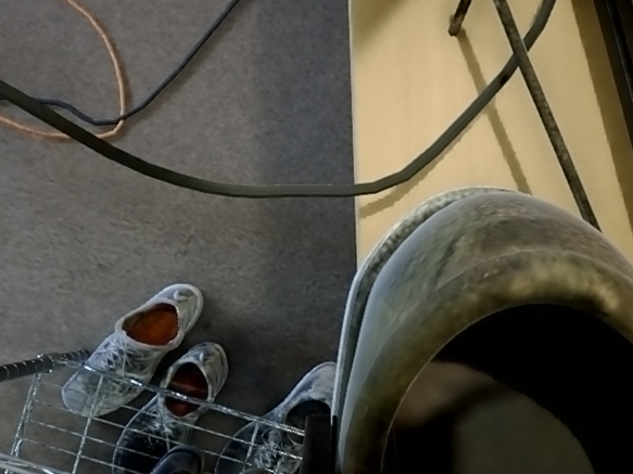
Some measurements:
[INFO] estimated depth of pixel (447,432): 163 mm
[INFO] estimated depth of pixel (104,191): 1128 mm
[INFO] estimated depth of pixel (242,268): 1106 mm
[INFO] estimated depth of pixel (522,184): 235 mm
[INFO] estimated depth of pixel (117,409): 1093 mm
